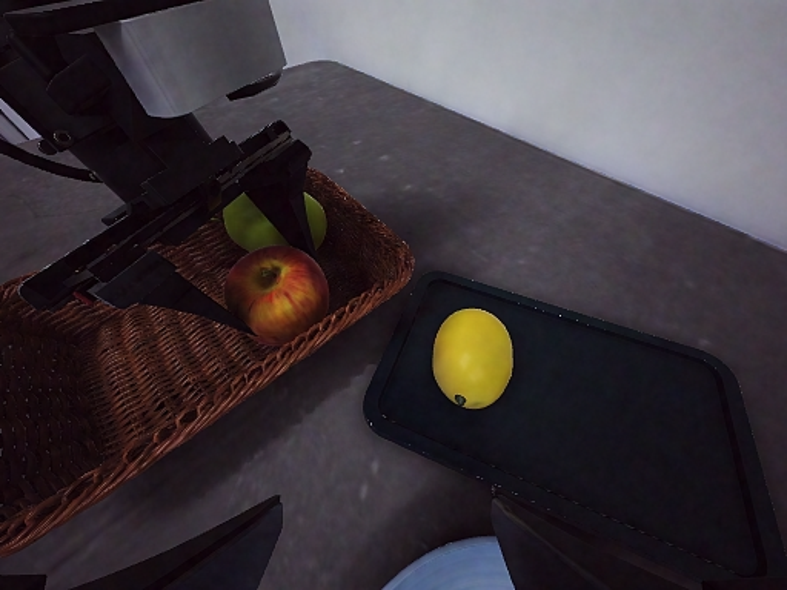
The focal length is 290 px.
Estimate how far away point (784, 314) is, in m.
0.27
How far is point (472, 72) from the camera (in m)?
0.47
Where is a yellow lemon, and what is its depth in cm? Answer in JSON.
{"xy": [486, 348], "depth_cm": 18.5}
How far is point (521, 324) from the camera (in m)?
0.26
